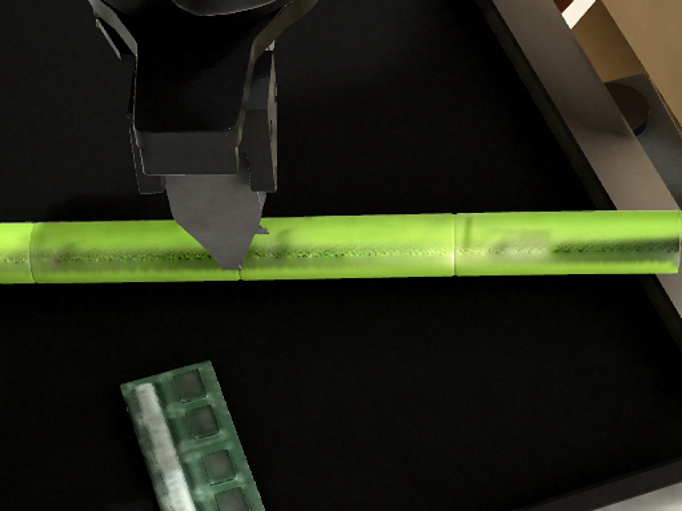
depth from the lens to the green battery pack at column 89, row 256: The depth of the green battery pack at column 89, row 256 is 0.685 m.
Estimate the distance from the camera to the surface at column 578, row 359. The camera sees the surface at column 578, row 359 at a depth of 0.676 m.
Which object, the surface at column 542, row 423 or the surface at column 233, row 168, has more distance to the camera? Seen from the camera, of the surface at column 542, row 423 and the surface at column 233, row 168 the further one is the surface at column 542, row 423.
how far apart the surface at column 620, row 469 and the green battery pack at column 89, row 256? The actual distance between the surface at column 620, row 469 and the green battery pack at column 89, row 256 is close to 0.173 m.
